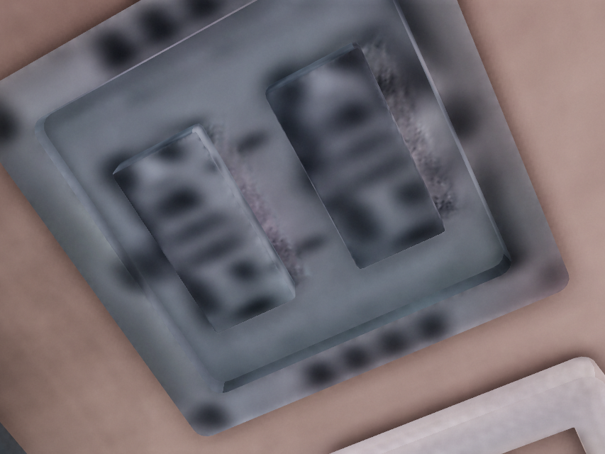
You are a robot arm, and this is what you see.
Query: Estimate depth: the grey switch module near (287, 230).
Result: 13 cm
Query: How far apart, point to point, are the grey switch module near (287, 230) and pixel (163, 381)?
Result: 4 cm
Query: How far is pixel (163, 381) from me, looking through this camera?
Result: 14 cm
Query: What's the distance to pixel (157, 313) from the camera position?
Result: 14 cm
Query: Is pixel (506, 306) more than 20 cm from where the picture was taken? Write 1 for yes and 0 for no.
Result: 0
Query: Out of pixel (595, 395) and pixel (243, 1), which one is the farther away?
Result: pixel (595, 395)
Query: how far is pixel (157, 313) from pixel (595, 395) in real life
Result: 10 cm
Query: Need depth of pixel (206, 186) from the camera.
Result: 13 cm
